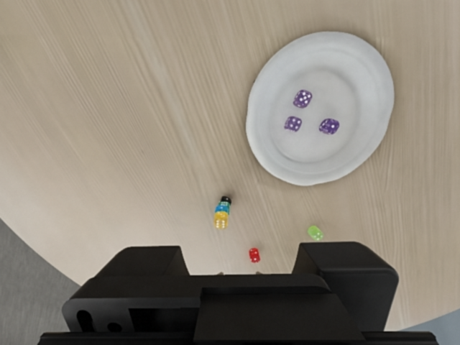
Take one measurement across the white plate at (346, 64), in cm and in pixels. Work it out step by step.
Real size ≈ 15.3 cm
Opposite edges: (248, 108), (392, 108)
Size in the image = 392 - 248 = 144 px
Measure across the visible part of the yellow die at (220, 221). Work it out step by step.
Real size ≈ 1.8 cm
Opposite edges: (220, 211), (220, 229)
Size in the image = 229 - 211 = 18 px
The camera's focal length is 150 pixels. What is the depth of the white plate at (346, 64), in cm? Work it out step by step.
Depth = focal length × real size / size in the image = 150 × 15.3 / 144 = 15.9 cm
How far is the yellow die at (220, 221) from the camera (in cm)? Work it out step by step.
Depth = focal length × real size / size in the image = 150 × 1.8 / 18 = 15.0 cm
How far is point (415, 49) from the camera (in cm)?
15.3
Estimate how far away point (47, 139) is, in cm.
18.8
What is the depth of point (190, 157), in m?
0.19
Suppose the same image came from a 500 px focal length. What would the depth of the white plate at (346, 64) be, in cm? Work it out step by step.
Depth = focal length × real size / size in the image = 500 × 15.3 / 144 = 53.1 cm
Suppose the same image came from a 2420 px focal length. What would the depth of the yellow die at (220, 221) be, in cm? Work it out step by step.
Depth = focal length × real size / size in the image = 2420 × 1.8 / 18 = 242.0 cm
